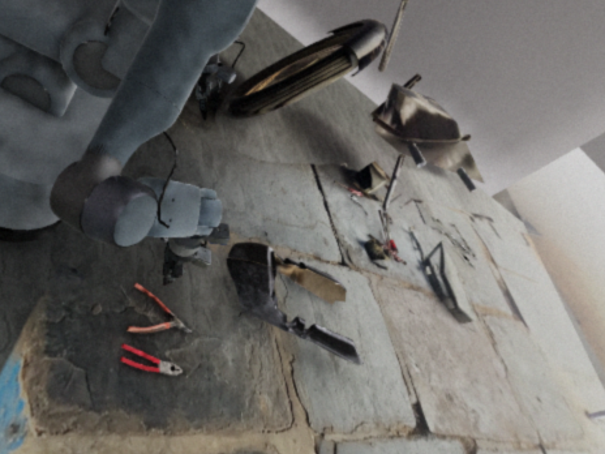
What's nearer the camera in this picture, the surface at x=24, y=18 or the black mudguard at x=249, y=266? the surface at x=24, y=18
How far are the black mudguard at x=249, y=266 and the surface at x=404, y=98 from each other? around 0.97 m
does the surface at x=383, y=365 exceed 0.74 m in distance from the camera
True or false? true
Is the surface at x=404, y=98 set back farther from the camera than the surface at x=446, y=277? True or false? false
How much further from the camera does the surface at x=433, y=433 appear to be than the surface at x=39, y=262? around 0.80 m
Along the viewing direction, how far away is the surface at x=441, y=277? around 2.44 m
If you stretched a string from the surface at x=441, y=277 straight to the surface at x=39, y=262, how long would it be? around 1.94 m
